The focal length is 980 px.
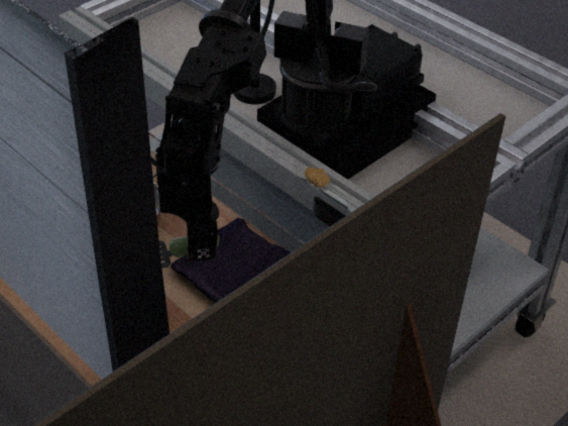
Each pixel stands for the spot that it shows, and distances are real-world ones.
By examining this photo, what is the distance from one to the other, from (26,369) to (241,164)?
0.50 meters

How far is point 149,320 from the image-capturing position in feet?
2.80

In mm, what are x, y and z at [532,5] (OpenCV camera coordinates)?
(620, -518, 2447)

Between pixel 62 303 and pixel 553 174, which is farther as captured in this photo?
pixel 553 174

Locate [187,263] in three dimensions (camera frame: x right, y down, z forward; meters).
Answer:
(-0.101, 0.053, 1.023)

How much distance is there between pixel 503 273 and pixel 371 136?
1.323 feet

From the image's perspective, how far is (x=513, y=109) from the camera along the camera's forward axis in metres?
1.34

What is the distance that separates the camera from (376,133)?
1.22m

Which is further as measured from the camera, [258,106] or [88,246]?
[258,106]

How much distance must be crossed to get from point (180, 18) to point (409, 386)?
0.71 metres

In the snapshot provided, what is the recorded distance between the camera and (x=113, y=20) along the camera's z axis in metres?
1.46

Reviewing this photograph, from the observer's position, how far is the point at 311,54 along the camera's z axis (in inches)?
46.51

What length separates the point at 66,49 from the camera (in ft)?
2.15

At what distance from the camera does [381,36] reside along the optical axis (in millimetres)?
1274

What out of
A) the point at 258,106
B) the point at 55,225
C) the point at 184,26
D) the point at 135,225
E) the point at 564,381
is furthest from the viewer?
the point at 564,381

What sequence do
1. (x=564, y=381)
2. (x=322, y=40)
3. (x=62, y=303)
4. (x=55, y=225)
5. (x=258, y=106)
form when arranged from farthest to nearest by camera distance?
(x=564, y=381) → (x=258, y=106) → (x=322, y=40) → (x=62, y=303) → (x=55, y=225)

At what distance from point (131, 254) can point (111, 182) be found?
8.5cm

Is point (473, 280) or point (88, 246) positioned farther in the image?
point (473, 280)

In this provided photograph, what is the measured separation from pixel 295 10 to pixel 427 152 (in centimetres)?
38.4

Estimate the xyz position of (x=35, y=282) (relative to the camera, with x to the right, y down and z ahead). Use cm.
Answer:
(-23.9, 6.7, 93.8)

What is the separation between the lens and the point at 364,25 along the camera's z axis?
1.49 meters

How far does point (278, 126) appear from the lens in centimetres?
123.7

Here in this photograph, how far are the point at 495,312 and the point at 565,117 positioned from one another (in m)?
0.32
